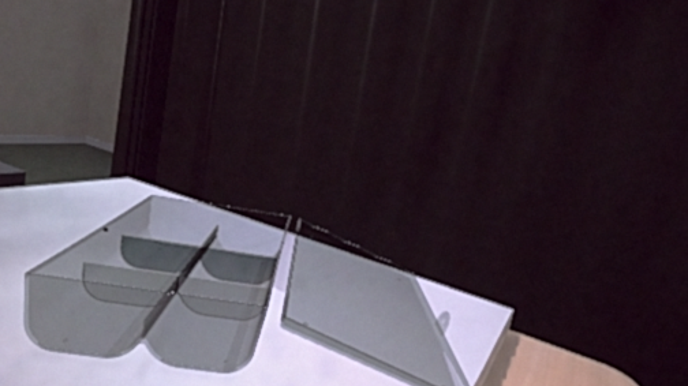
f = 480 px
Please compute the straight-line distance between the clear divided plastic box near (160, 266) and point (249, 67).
5.1 feet
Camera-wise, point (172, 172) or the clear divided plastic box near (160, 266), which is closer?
the clear divided plastic box near (160, 266)
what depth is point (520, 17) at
4.0 feet
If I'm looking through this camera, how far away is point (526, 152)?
4.0 feet
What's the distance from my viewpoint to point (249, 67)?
5.9 feet
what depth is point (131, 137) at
5.4 feet
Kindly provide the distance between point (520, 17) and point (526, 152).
1.1 feet
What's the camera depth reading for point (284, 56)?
5.6 feet
